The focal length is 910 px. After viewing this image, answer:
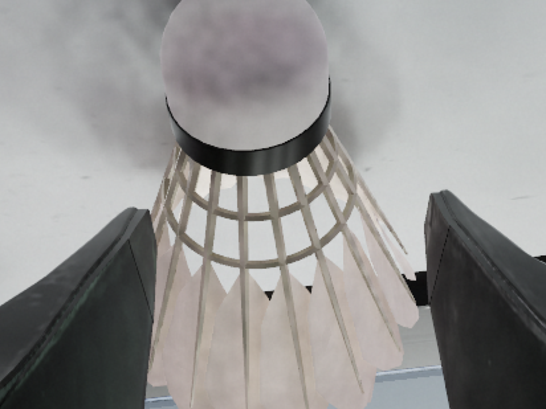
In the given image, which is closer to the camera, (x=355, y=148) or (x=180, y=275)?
(x=180, y=275)

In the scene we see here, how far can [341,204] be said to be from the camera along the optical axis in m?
0.234

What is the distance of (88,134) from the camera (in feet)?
0.621

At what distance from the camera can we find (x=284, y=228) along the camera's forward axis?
0.813 feet

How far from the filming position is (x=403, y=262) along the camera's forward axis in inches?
7.73

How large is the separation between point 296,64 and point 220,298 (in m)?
0.053

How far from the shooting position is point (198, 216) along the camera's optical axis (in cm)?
23.6

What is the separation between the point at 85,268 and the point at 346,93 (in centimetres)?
8.2

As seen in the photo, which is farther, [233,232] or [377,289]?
[233,232]

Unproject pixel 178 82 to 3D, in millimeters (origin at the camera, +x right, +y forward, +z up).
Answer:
(-14, 133, 18)

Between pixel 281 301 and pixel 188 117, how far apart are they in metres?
0.043

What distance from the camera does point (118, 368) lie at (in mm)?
121

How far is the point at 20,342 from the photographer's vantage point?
0.091 m

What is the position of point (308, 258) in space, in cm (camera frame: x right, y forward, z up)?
(1.1, 27.3, -1.6)

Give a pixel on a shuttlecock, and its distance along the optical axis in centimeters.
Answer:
[245,369], 17.2 centimeters

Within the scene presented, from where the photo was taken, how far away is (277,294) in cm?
16.2

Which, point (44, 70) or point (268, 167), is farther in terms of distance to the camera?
point (44, 70)

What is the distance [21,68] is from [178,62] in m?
0.045
